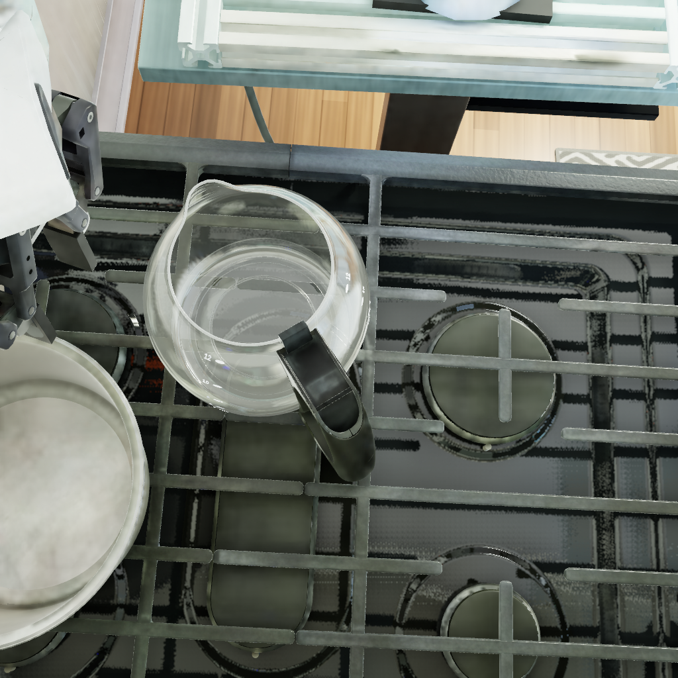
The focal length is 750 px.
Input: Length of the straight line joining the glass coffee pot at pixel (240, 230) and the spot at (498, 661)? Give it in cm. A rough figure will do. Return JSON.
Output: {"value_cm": 37}
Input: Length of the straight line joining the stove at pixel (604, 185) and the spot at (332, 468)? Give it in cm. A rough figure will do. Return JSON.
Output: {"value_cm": 32}
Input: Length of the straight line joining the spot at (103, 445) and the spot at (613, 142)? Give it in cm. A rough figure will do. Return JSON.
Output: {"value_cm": 148}
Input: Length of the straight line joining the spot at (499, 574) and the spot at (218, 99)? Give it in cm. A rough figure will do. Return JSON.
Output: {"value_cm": 136}
